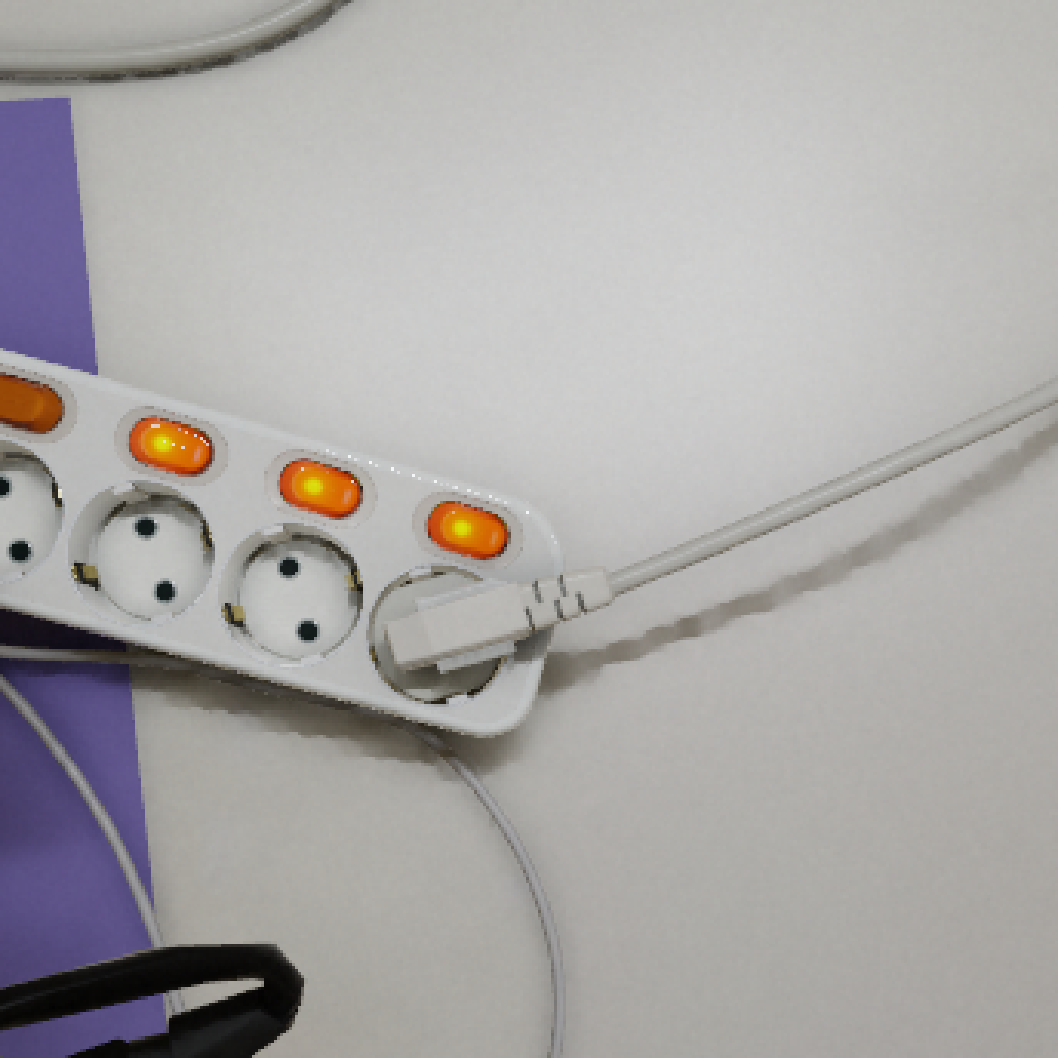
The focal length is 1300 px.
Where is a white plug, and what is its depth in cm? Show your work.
Pixel: (413, 622)
Edges: (378, 654), (611, 585)
Size in pixels = √((611 - 378)² + (654 - 585)²) = 243 px
Physical size ≈ 6.9 cm
Depth = focal length × physical size / size in pixels = 1300 × 6.9 / 243 = 36.9 cm
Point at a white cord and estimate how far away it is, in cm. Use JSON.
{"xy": [921, 456], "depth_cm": 33.7}
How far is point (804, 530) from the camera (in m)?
0.407
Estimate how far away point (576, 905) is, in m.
0.401
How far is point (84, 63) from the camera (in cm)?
38.6
